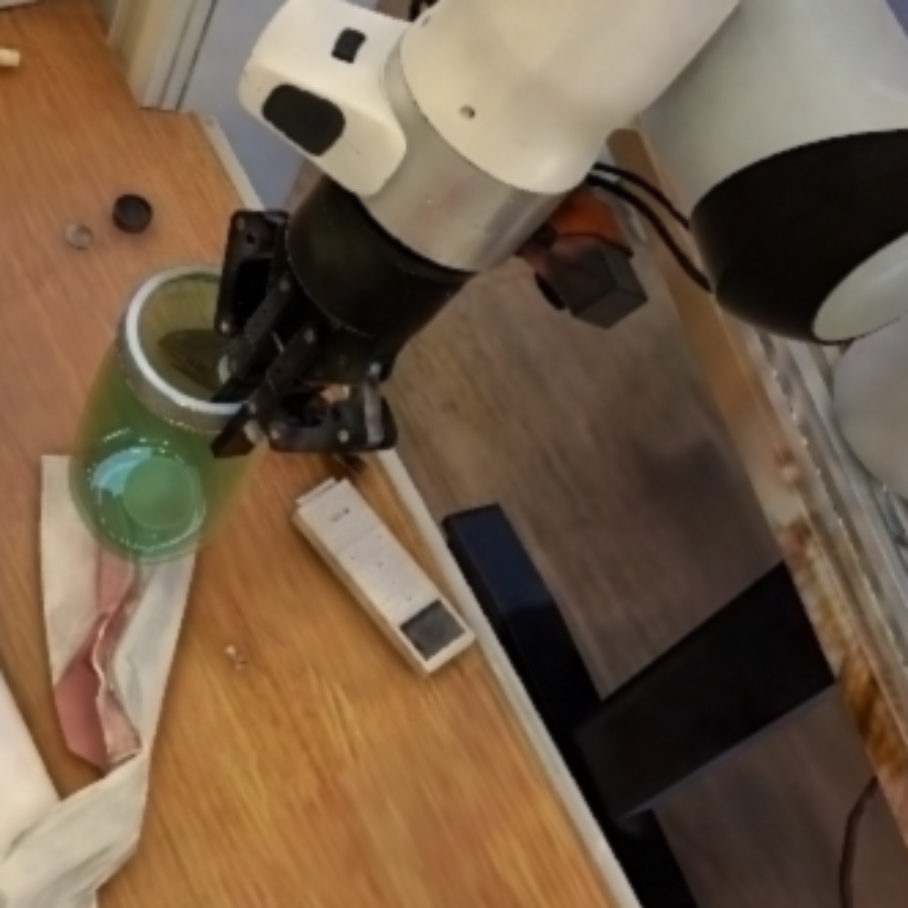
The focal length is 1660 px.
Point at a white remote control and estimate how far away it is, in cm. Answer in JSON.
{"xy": [327, 506], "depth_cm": 102.2}
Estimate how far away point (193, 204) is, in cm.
110.2
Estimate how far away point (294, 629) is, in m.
1.000
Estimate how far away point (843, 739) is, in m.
1.984
